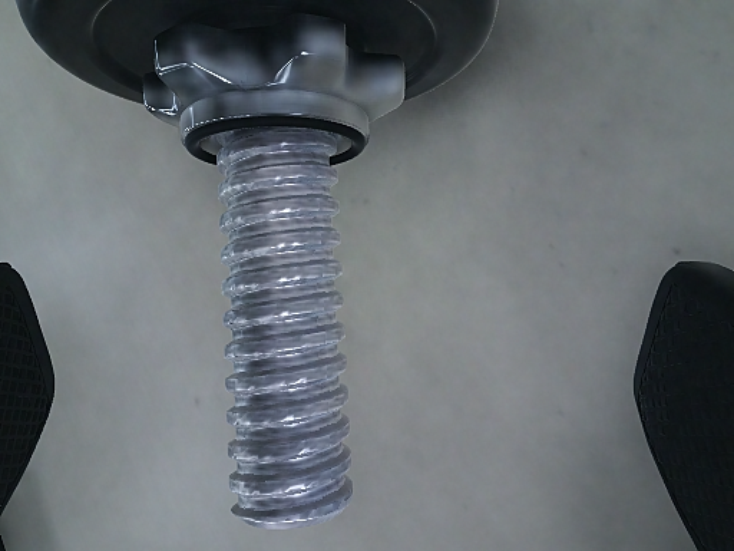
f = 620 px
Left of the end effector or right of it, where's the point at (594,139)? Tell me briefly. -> Right!
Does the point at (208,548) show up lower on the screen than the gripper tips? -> Yes.
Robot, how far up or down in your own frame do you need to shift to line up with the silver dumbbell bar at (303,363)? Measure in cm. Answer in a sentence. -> Go 2.7 centimetres down.
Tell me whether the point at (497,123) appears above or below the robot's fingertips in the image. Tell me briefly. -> In the image, the point at (497,123) is above the robot's fingertips.
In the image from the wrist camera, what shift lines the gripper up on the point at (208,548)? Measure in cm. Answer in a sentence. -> It needs 5.1 centimetres to the left and 14.3 centimetres down.
